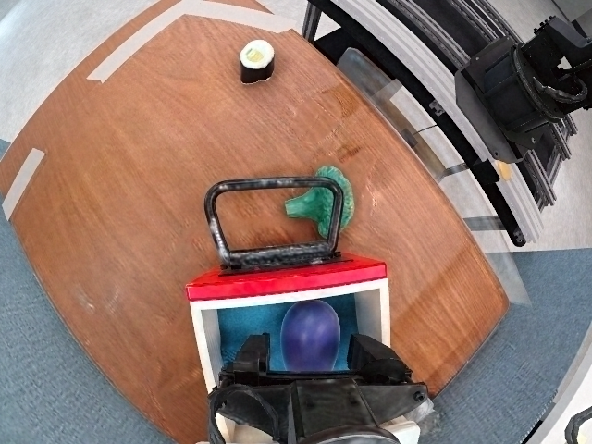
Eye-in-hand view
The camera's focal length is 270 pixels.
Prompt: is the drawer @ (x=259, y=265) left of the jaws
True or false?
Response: true

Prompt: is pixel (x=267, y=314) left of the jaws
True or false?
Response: true

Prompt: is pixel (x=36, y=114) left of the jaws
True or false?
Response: true

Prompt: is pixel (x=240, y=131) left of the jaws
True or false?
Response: true

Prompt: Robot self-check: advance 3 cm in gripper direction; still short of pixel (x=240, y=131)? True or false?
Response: true

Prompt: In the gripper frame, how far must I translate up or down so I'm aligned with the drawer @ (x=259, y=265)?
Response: To line the gripper up with the drawer @ (x=259, y=265) in its own frame, it must move 5.4 cm up.

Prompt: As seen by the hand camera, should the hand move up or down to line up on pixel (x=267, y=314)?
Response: Aiming the end effector at pixel (x=267, y=314) requires, in the camera image, a move up.

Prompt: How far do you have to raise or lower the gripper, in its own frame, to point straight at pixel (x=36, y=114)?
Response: Relative to where the jaws point in the wrist view, pixel (x=36, y=114) is 21.4 cm up.

